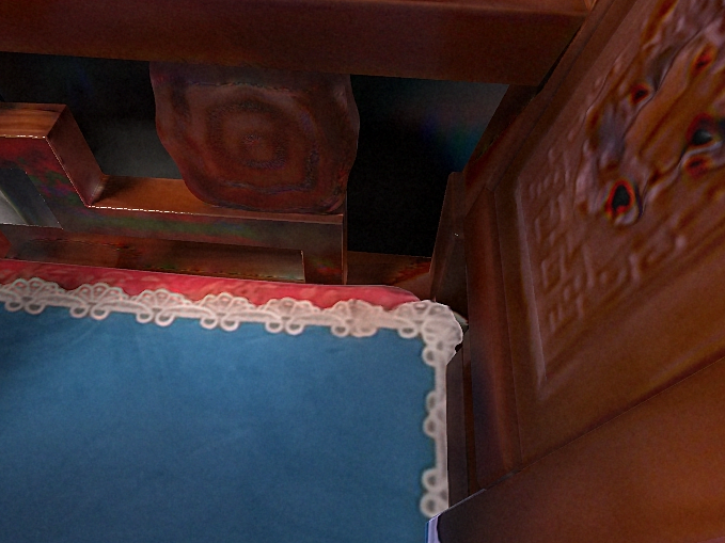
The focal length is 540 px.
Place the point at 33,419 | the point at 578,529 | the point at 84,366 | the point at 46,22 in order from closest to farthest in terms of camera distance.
the point at 578,529, the point at 46,22, the point at 33,419, the point at 84,366

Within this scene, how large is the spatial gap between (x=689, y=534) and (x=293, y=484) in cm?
24.5

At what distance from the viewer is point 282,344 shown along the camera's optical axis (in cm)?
39.5

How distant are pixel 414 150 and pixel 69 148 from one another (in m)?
0.311

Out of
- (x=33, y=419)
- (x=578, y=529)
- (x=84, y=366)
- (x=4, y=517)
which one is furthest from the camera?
(x=84, y=366)

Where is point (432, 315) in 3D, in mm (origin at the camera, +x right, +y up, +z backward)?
(52, -32, -397)

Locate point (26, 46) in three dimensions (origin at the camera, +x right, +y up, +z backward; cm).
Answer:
(-17.6, 11.8, -28.1)

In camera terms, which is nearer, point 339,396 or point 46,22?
point 46,22

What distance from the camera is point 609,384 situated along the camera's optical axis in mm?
185

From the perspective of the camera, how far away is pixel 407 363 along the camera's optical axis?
0.380 m

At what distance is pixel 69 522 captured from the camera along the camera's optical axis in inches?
12.74

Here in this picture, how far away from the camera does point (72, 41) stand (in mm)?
276

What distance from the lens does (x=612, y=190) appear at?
7.82 inches

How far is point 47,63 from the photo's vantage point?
49.7cm

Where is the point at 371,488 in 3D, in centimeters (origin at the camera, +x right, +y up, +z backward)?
(0.5, -13.6, -33.8)

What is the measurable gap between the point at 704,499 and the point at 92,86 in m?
0.563

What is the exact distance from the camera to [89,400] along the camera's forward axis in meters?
0.369

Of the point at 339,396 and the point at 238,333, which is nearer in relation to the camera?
the point at 339,396

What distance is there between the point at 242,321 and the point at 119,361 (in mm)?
91

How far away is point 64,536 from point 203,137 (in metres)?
0.252

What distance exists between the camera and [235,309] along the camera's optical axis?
0.413 metres

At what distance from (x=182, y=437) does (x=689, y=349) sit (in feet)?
1.003

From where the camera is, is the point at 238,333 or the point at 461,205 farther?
the point at 238,333
